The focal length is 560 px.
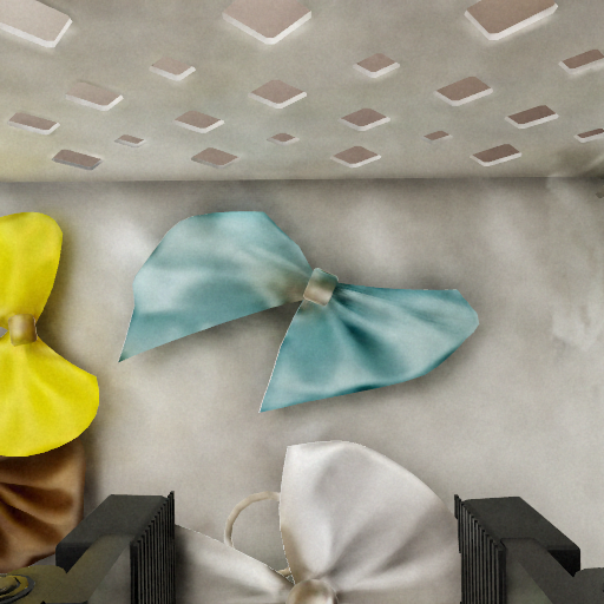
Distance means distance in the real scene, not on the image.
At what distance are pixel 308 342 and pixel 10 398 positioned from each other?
0.171 feet

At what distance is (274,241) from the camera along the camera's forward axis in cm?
9.9

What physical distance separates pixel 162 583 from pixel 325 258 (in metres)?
0.060

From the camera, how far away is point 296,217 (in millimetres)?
105

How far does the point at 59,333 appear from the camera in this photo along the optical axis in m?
0.106

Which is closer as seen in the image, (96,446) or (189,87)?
(189,87)

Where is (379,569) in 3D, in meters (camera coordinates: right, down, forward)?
(0.011, 0.037, 0.077)

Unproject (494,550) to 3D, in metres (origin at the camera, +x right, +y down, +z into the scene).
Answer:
(0.021, 0.028, 0.062)

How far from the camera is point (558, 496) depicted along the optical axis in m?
0.104

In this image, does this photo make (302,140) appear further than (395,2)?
Yes

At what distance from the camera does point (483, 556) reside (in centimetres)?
6.6

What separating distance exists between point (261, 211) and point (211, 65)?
0.141 ft

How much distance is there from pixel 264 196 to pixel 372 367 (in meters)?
0.037

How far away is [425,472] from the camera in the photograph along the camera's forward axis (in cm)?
10.5

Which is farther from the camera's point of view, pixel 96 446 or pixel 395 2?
pixel 96 446

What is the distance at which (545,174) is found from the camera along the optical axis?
102mm

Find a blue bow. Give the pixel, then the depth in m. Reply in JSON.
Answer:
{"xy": [174, 286], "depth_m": 0.098}

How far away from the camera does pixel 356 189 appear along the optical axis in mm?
105
